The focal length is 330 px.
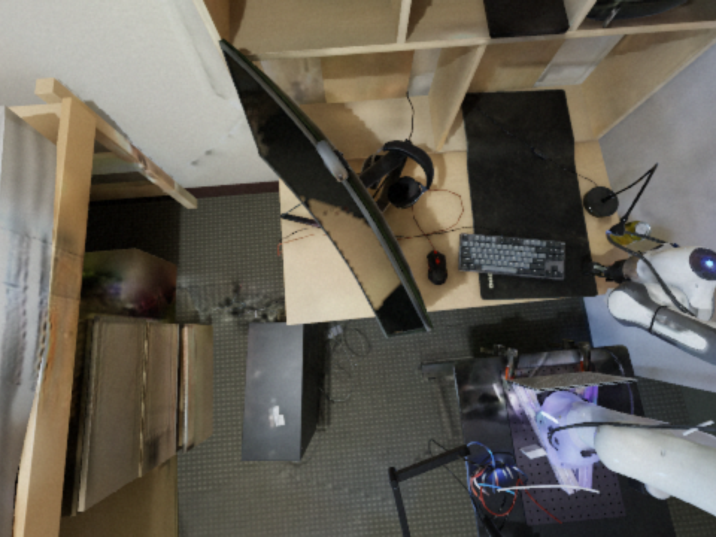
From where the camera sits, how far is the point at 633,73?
1034 mm

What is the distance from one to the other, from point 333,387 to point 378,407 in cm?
26.9

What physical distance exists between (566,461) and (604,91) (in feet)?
4.043

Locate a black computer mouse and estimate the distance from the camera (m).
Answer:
[437,264], 1.110 m

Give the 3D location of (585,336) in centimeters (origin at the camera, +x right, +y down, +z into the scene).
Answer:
(129.7, 38.7, 185.4)

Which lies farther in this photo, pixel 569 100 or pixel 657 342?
pixel 657 342

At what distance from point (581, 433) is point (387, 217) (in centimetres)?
85.1

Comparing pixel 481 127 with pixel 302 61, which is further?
pixel 481 127

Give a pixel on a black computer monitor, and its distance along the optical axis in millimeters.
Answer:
(263, 102), 729 millimeters

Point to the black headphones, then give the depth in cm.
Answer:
[412, 190], 100.5 cm

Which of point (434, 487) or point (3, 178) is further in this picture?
point (434, 487)

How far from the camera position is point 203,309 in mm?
1891

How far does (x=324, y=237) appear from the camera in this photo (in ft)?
3.821

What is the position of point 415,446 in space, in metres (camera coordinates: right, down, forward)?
(0.308, 0.951, 1.738)

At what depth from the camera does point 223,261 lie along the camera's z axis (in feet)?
6.394

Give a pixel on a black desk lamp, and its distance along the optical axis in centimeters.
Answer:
(603, 202), 116.1 centimeters

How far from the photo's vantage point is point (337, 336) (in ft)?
6.094

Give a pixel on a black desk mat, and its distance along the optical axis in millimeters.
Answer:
[500, 185], 1198 millimeters

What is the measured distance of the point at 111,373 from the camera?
112.7 centimetres

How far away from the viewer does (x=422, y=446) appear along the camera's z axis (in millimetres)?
1738

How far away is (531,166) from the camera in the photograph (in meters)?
1.213

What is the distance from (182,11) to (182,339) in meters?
1.347
